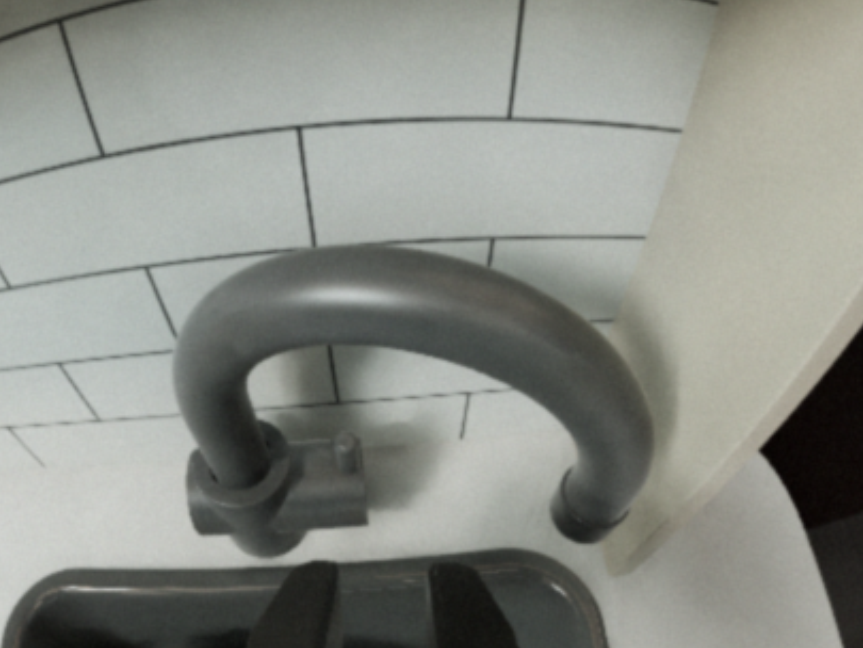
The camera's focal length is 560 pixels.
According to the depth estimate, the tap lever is 18 cm from the camera.
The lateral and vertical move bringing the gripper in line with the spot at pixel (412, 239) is 1 cm right and 9 cm up.
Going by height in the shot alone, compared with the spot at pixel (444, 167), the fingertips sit lower.
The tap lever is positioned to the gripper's left.
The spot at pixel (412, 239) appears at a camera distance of 15 cm.
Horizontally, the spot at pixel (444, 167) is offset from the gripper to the right.
